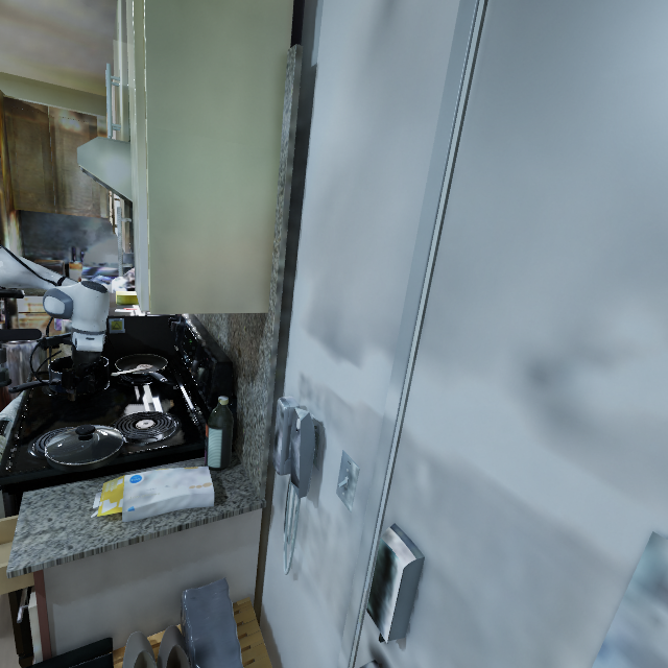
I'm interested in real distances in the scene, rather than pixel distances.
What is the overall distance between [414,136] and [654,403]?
495mm

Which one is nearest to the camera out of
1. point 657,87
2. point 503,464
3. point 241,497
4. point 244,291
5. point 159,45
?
point 657,87

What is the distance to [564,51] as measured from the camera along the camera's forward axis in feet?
1.40

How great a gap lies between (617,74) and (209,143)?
2.519 ft

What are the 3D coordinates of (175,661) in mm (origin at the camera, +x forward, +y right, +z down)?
(1027, -412, 852)

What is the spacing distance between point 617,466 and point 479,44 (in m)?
0.54

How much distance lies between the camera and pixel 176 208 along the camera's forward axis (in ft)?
2.94

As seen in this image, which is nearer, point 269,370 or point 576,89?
point 576,89

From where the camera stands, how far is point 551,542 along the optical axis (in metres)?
0.46

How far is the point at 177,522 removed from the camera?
1081 millimetres

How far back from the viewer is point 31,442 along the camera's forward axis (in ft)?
4.08

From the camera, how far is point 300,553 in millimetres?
1071

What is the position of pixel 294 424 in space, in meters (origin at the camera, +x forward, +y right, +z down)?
(0.947, -0.094, 0.217)

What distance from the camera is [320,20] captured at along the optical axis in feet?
2.94

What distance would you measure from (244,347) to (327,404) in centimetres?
46.9

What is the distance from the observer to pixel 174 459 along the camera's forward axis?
1.32m

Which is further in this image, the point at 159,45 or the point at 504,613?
the point at 159,45
